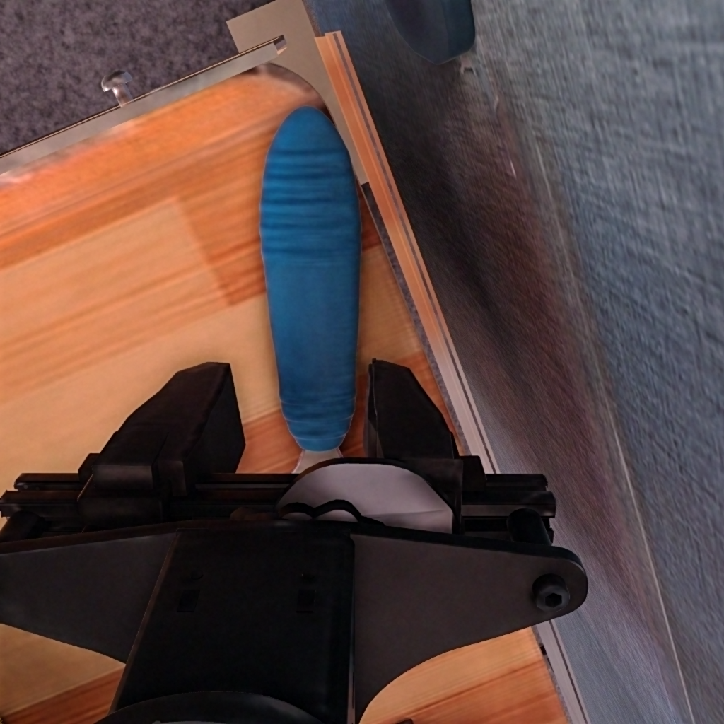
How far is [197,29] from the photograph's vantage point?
0.702 m

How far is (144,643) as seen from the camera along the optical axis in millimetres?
95

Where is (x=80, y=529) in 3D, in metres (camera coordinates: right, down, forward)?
(-0.052, 0.031, 0.138)

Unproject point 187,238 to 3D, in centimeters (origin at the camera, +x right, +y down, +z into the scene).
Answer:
(-4.2, -3.0, 18.1)

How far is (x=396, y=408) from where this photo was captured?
148 millimetres

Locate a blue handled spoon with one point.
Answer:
[319,215]

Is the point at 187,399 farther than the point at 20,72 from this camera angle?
No

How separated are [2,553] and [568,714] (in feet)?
3.897

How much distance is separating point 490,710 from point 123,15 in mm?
670

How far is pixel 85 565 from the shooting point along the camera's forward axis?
11.9 centimetres

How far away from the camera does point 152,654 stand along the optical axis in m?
0.093

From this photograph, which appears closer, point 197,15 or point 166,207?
point 166,207

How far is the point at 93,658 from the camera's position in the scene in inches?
8.86

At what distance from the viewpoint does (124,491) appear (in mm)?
132

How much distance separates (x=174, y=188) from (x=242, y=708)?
5.10 inches

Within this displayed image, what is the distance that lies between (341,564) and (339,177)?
9.2 cm

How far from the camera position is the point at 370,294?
0.632 ft

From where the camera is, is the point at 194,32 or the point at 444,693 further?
the point at 194,32
